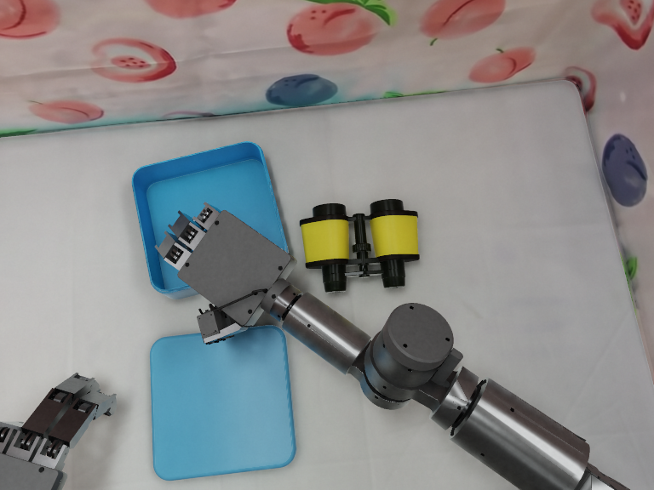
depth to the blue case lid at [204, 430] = 73.0 cm
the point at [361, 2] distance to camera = 59.8 cm
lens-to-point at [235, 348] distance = 75.7 cm
